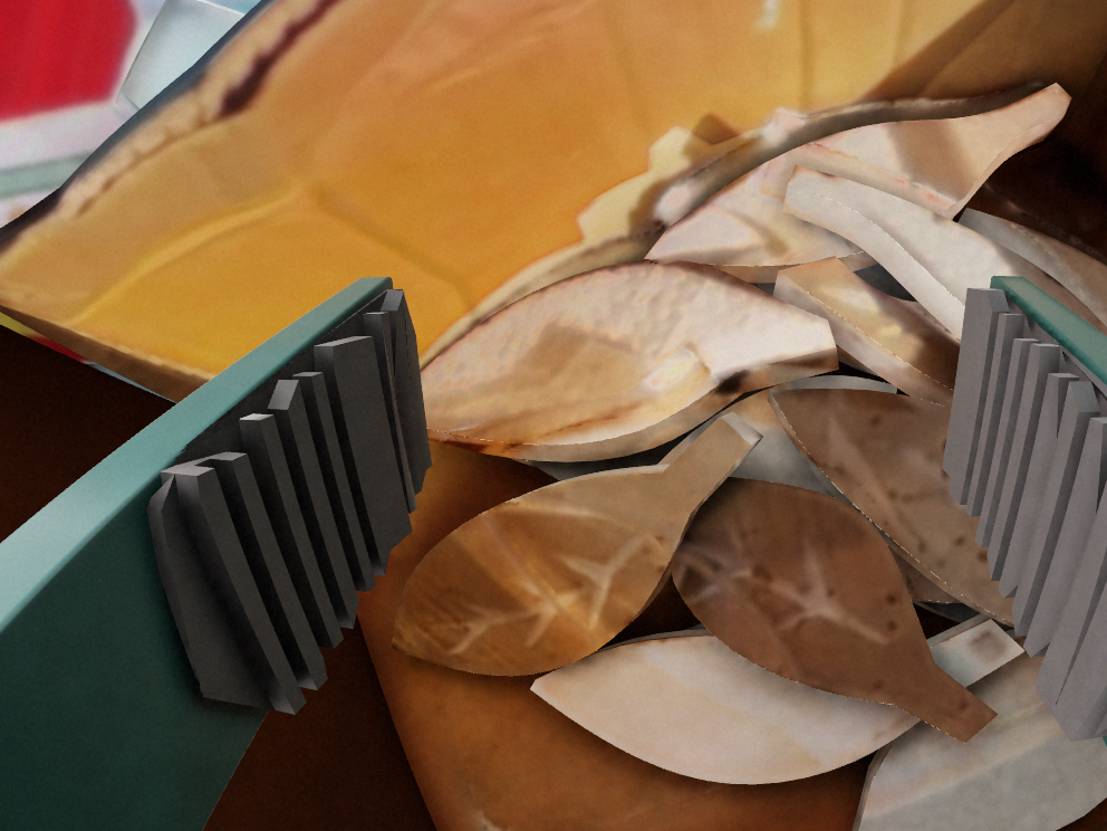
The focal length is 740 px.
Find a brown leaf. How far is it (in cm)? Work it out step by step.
Pixel: (504, 589)
Opposite edges: (554, 483), (614, 636)
Size in the image = √((614 − 554)² + (636 − 483)²) = 164 px
Physical size ≈ 3.7 cm
Distance = focal length × physical size ÷ size in the image = 740 × 3.7 ÷ 164 = 16.7 cm
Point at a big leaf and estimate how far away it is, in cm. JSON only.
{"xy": [658, 362], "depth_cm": 17.1}
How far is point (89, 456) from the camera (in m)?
0.11
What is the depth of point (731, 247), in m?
0.18
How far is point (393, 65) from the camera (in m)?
0.11
